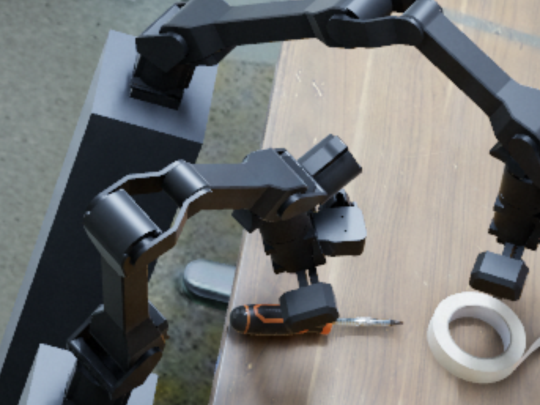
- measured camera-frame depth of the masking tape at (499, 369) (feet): 14.3
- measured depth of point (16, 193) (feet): 18.1
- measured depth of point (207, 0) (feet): 14.5
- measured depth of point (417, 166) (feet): 15.0
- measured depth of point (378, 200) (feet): 14.8
